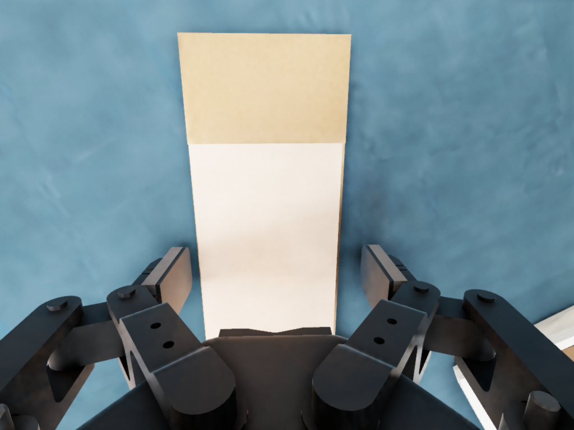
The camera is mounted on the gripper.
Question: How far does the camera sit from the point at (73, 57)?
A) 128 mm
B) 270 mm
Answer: A

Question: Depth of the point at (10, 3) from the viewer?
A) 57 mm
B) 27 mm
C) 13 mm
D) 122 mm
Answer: D

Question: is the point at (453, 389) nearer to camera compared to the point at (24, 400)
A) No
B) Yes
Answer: A

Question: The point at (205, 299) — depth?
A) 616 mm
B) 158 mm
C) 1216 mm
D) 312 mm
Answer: B

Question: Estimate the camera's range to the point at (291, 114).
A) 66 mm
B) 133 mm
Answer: B

